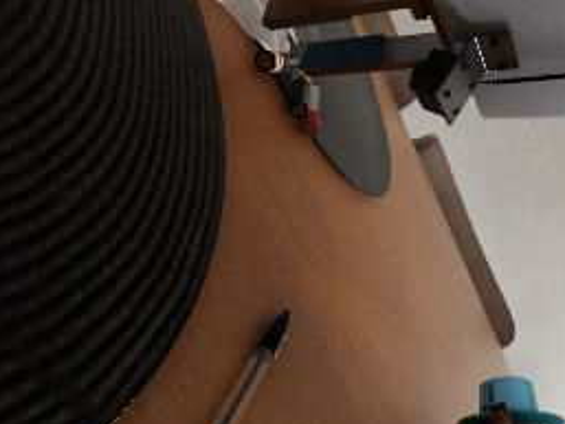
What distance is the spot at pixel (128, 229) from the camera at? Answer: roughly 0.196 meters
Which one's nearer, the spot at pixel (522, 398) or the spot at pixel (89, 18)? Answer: the spot at pixel (89, 18)
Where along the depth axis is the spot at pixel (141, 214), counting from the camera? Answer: roughly 0.205 meters
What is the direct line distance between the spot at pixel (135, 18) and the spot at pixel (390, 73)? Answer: roughly 0.689 meters
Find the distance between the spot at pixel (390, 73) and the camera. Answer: roughly 0.873 meters
